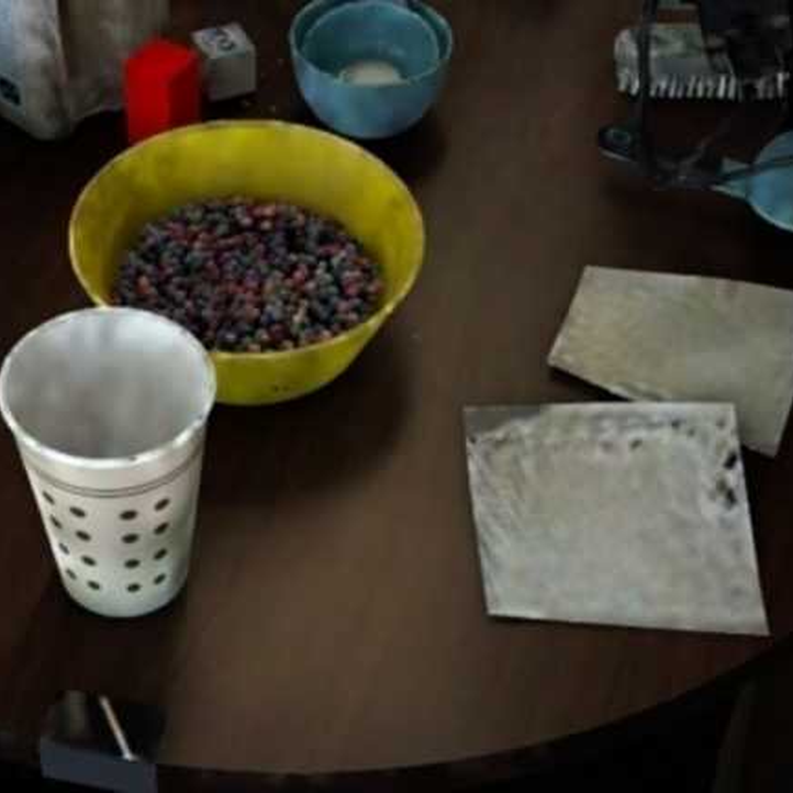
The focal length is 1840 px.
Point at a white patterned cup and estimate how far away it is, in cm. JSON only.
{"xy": [87, 386], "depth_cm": 80.6}
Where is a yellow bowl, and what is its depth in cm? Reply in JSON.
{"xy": [224, 149], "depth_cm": 96.6}
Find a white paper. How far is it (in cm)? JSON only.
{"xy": [749, 335], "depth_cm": 94.9}
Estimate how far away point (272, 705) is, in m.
0.791
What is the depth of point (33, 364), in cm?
77.9
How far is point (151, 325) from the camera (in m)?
0.782
